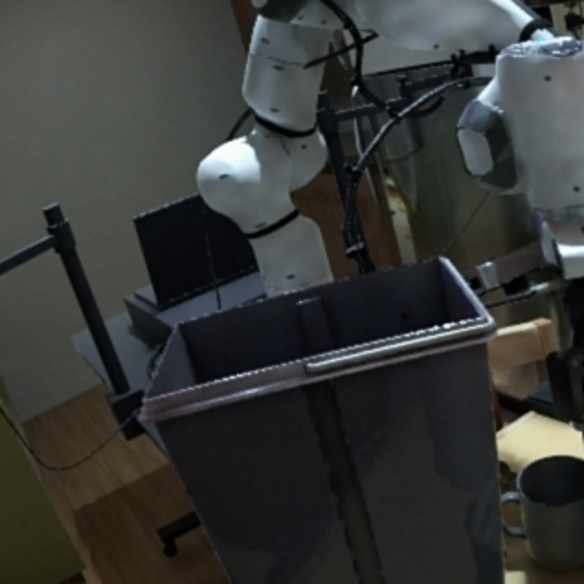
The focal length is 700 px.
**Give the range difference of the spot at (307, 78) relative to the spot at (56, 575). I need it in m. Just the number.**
-1.04

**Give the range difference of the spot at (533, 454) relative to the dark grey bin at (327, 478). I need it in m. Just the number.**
0.42

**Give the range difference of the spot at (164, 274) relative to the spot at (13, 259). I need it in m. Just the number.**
0.41

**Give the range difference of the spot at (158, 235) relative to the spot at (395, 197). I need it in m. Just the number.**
-0.88

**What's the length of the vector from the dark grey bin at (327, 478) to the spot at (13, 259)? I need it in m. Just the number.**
0.89

